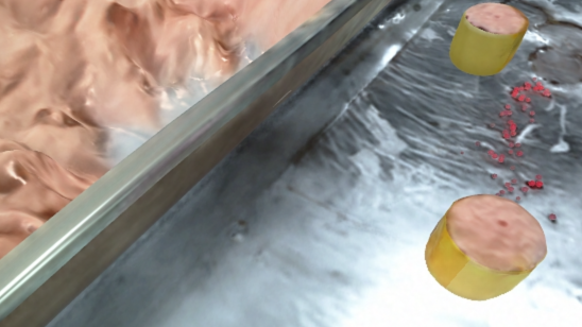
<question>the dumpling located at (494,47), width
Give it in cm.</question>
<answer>about 3.8 cm</answer>
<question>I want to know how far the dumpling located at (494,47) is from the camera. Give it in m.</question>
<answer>about 0.250 m</answer>
